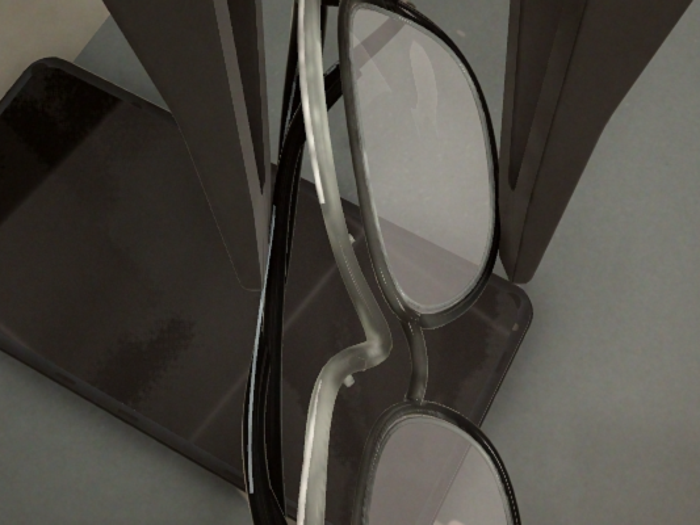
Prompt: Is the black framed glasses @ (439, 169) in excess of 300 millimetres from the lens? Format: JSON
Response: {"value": false}

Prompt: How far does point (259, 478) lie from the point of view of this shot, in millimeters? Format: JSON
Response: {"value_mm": 118}

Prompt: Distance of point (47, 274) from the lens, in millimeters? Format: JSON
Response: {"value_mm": 200}

